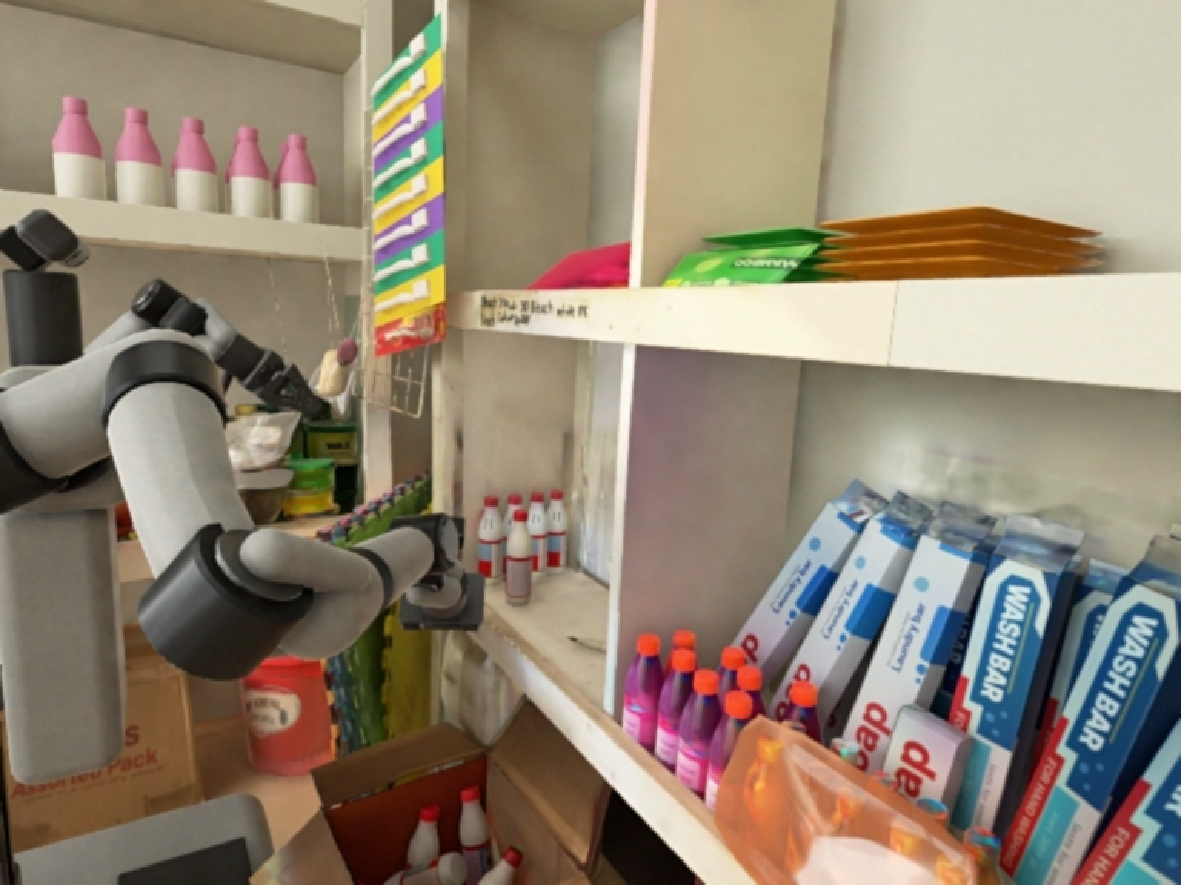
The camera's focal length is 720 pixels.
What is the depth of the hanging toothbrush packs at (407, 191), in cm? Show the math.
Actual size ≈ 43.7 cm
Edges: (406, 47), (410, 348)
Size in the image = √((410 - 406)² + (348 - 47)²) = 301 px
Distance = focal length × actual size / size in the image = 720 × 43.7 / 301 = 104.5 cm
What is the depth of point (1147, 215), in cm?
55.1
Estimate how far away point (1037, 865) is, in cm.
50.2
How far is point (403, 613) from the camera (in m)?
0.869
